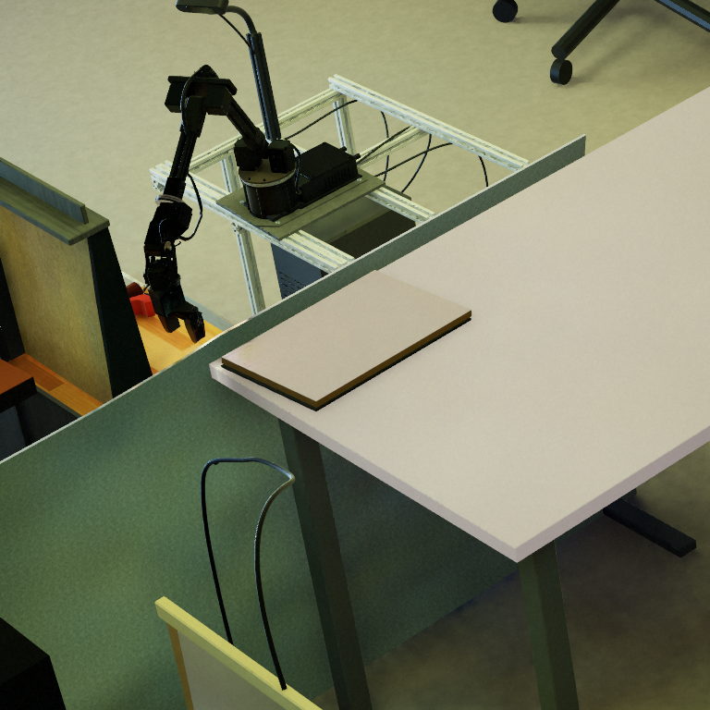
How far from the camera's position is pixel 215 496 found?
437.4 centimetres

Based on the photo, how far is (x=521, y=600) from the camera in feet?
15.570

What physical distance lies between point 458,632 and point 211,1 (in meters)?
1.127

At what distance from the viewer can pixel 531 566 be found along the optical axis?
3795 millimetres

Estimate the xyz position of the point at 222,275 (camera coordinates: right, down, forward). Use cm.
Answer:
(-27.4, -16.3, 579.9)

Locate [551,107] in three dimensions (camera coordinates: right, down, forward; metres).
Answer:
(0.432, -0.543, 6.180)

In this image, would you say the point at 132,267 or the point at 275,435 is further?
the point at 132,267

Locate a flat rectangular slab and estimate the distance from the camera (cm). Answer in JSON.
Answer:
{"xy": [402, 319], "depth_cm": 419.3}

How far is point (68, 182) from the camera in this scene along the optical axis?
6.244m

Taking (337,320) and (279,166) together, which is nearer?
(337,320)

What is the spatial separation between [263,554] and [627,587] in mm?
667

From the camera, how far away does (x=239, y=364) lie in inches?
163.75

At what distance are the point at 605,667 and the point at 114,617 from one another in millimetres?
824

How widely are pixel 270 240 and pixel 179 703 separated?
0.807 m

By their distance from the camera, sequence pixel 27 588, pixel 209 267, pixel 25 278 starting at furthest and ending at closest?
pixel 209 267, pixel 25 278, pixel 27 588

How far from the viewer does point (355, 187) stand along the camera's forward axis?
187.91 inches

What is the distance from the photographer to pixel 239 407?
4340 mm

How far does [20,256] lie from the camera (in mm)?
4456
